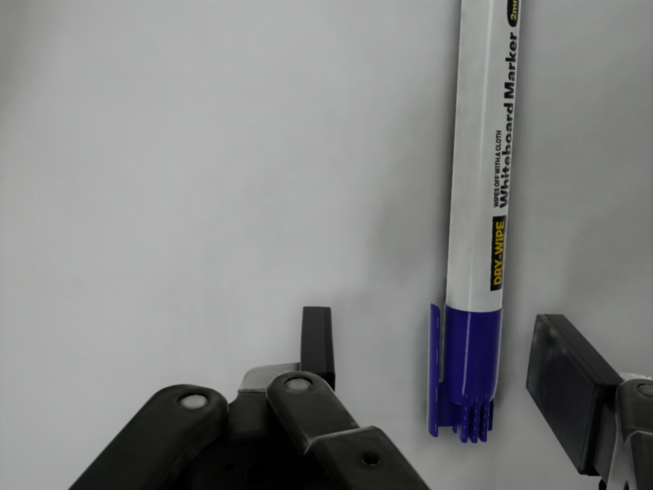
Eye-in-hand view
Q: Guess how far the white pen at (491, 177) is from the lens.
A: 6.7 inches.
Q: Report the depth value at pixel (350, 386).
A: 7.8 inches.
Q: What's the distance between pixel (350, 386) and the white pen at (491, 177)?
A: 2.9 inches.
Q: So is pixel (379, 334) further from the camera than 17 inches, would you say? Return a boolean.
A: False
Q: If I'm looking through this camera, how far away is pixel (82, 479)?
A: 3.7 inches.
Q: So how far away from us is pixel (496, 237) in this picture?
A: 6.8 inches.
